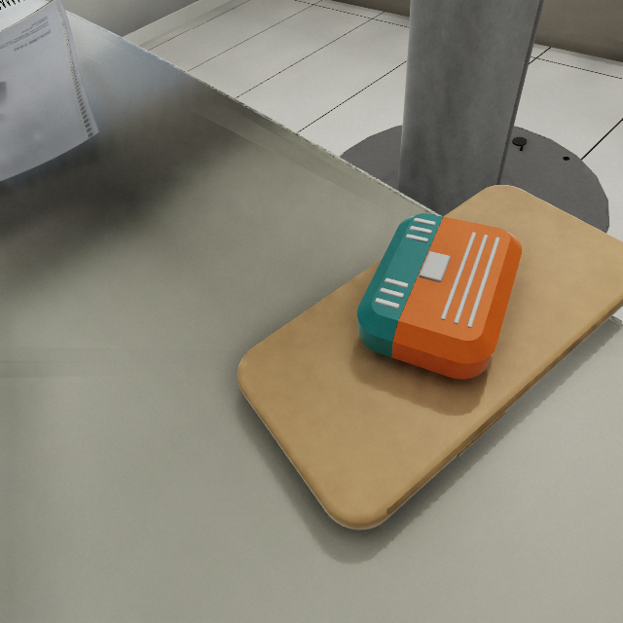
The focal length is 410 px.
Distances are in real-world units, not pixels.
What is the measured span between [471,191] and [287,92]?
56.24 inches

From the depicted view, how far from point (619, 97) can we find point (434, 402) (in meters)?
1.871

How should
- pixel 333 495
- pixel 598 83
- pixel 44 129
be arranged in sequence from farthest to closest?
1. pixel 598 83
2. pixel 44 129
3. pixel 333 495

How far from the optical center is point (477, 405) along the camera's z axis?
0.433 ft

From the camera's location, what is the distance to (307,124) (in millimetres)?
1649

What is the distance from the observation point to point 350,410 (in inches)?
5.38

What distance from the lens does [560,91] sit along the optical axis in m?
1.538

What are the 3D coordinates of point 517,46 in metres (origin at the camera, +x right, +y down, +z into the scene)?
(0.254, -0.327, 0.508)

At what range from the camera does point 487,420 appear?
129 millimetres

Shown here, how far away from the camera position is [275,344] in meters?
0.156

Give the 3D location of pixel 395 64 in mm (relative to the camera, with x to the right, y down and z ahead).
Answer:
(373, -1094, 1828)

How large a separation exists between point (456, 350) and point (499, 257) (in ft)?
0.128

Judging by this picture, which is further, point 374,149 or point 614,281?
point 374,149

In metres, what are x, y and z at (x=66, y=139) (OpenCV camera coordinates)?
(-0.163, -0.115, 0.275)

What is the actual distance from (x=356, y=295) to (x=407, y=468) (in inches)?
2.67

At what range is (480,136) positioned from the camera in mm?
594

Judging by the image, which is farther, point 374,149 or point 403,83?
point 403,83

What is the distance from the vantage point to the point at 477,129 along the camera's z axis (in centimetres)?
58.5

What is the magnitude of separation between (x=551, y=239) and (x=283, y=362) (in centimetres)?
11.8

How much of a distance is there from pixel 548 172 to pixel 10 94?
0.845m

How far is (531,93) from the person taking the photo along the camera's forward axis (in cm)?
155.4

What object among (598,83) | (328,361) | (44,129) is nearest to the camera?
(328,361)

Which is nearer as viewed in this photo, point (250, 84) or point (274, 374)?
point (274, 374)
